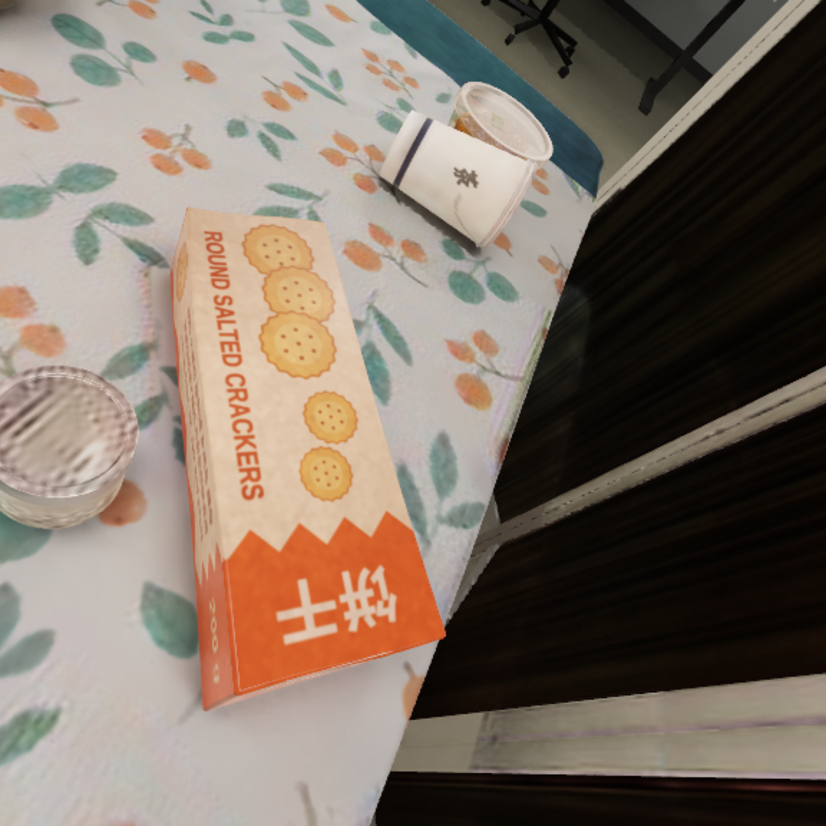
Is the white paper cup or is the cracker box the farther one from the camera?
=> the white paper cup
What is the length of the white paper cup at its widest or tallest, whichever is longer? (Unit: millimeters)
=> about 103 mm
